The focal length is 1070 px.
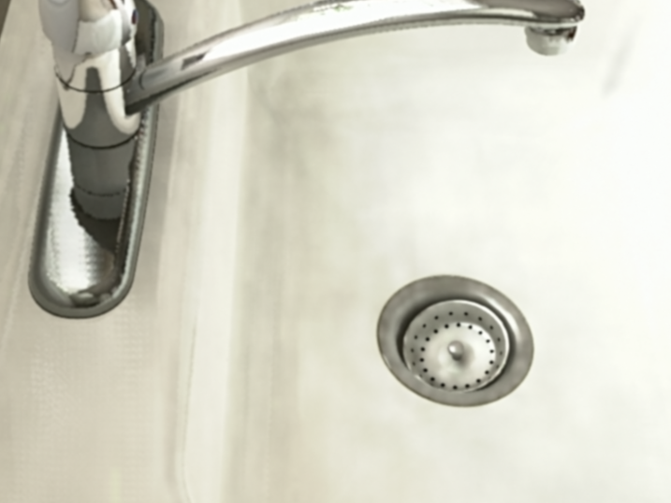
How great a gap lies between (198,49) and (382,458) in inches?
12.59

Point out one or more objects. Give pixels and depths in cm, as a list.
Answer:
- faucet (70,269): 55.4 cm
- sink drain strainer (450,346): 81.7 cm

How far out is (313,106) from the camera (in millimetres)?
925

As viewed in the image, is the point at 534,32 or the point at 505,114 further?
the point at 505,114

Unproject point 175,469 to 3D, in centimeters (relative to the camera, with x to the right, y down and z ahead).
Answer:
(-7.6, 10.4, 50.7)

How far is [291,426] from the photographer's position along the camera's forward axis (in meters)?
0.741

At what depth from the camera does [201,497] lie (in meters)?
0.573

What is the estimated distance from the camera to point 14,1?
70.1cm

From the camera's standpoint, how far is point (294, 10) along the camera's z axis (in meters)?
0.537

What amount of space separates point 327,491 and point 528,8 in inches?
14.22

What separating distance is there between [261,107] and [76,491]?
475 mm

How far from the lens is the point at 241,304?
0.766 meters

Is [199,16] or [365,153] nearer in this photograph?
[199,16]

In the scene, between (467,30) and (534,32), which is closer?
(534,32)

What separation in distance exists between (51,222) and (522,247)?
417mm

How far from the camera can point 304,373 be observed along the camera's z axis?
77.0 cm

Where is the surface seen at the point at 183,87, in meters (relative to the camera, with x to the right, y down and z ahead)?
(-0.081, -0.087, 0.569)

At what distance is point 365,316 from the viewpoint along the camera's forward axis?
0.808 metres
